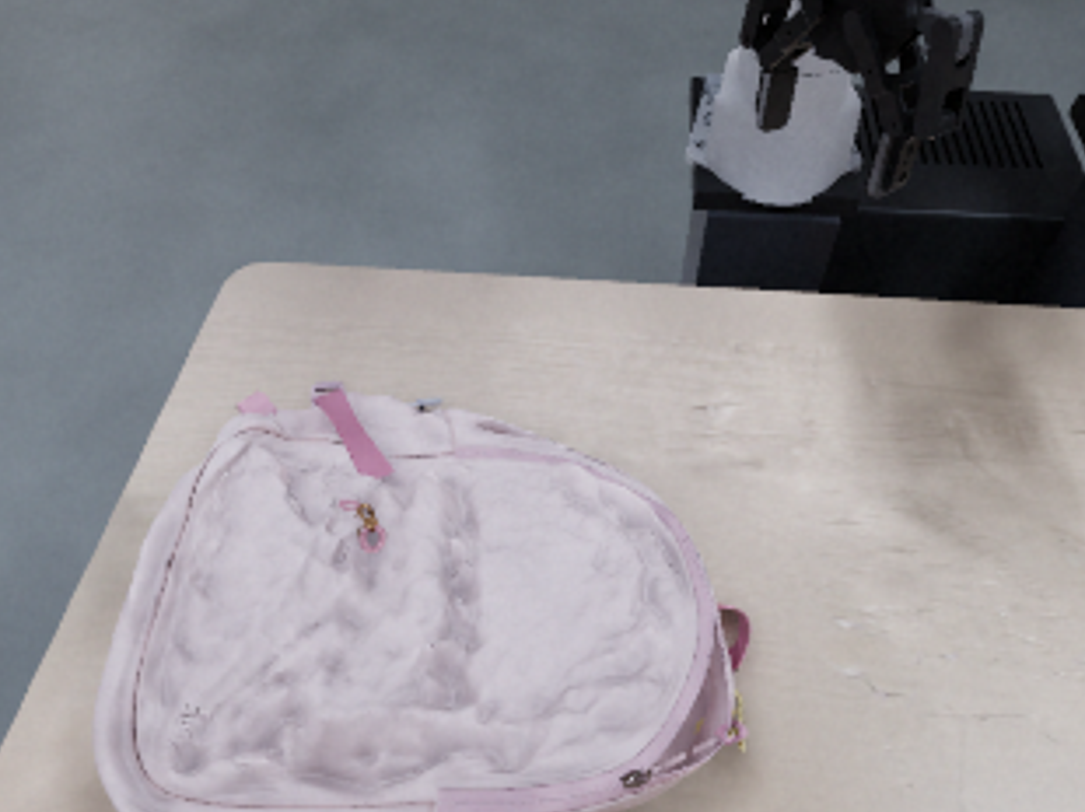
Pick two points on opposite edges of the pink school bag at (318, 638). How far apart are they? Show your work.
Actual size ≈ 40.8 cm
Opposite edges: (95, 708), (681, 526)
Size in the image = √((681 - 95)² + (708 - 526)²) = 614 px
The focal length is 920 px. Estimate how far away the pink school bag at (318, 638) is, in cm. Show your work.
Depth = focal length × actual size / size in the image = 920 × 40.8 / 614 = 61.1 cm
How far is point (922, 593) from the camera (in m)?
0.71
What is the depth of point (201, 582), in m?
0.64
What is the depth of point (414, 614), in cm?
63.6
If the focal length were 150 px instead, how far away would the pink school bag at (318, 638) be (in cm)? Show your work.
Depth = focal length × actual size / size in the image = 150 × 40.8 / 614 = 10.0 cm
